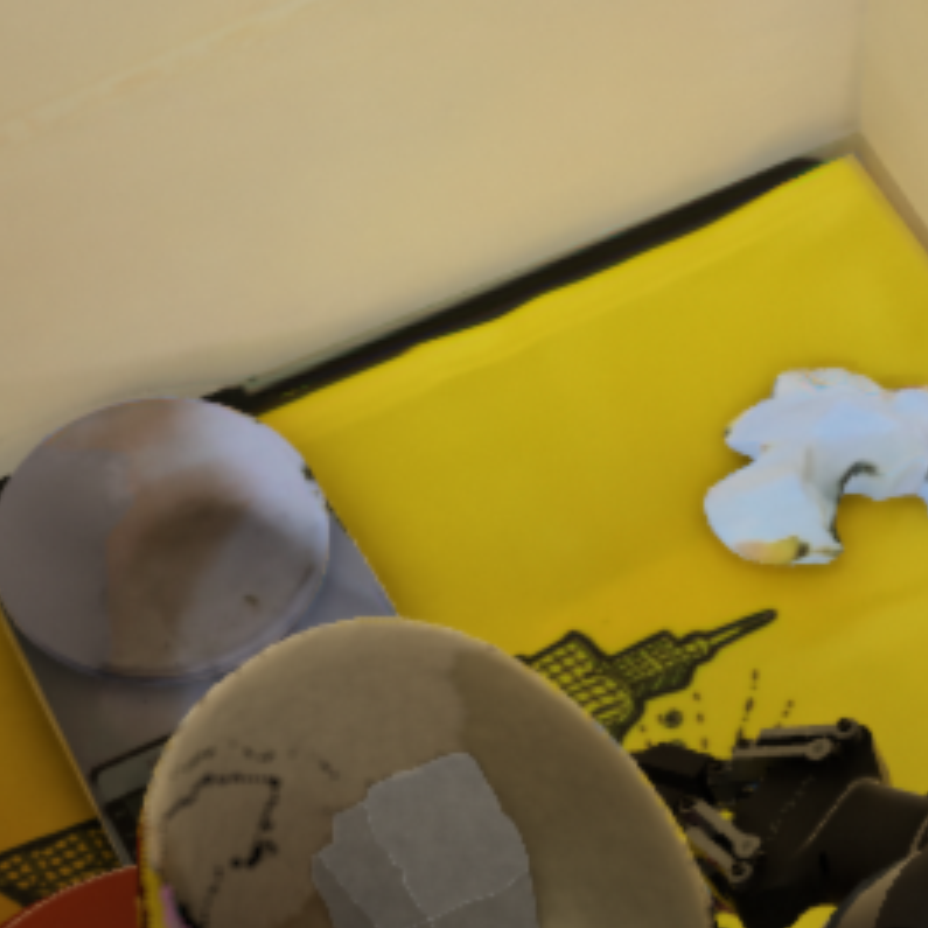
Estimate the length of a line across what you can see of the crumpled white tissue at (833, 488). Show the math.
True size ≈ 8.7 cm
Edges: (833, 368), (833, 556)
Size in pixels = 556 - 368 = 188 px
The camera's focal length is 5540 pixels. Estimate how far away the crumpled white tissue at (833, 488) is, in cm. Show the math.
Distance = focal length · true size / size in pixels = 5540 · 8.7 / 188 = 256.4 cm
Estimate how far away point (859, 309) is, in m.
2.507
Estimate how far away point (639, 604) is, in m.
2.428
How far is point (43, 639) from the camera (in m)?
2.399
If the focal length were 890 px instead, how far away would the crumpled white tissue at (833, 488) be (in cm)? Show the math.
Distance = focal length · true size / size in pixels = 890 · 8.7 / 188 = 41.2 cm
